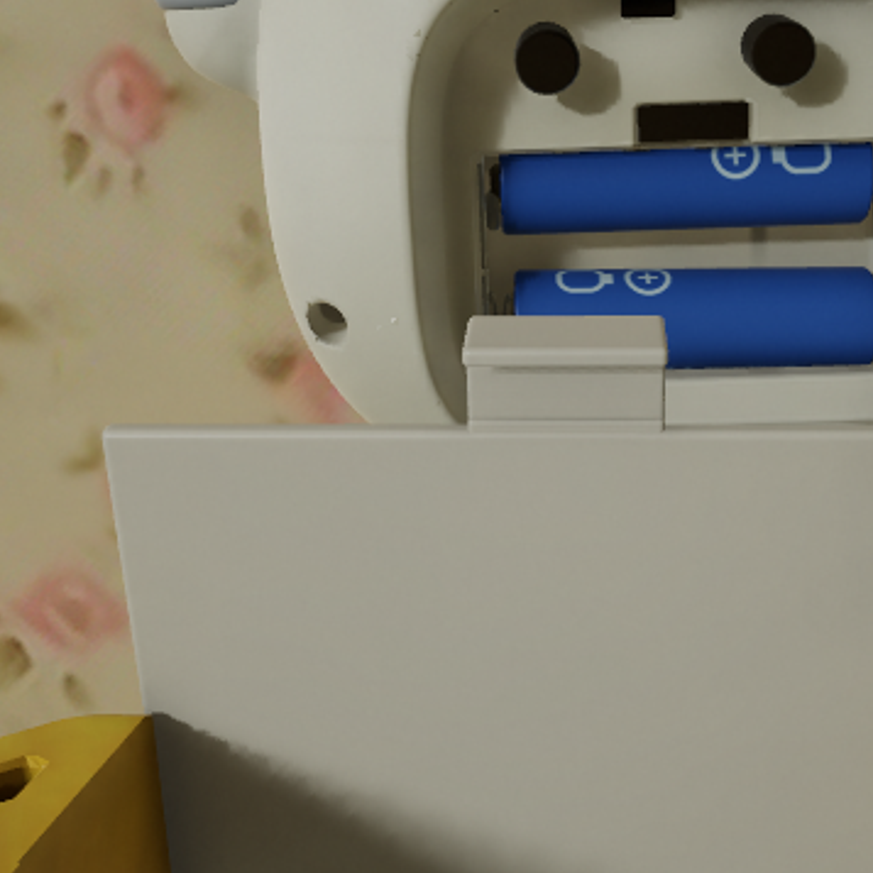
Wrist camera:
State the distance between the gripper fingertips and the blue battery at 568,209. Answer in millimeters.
Around 101 mm to the blue battery at 568,209.
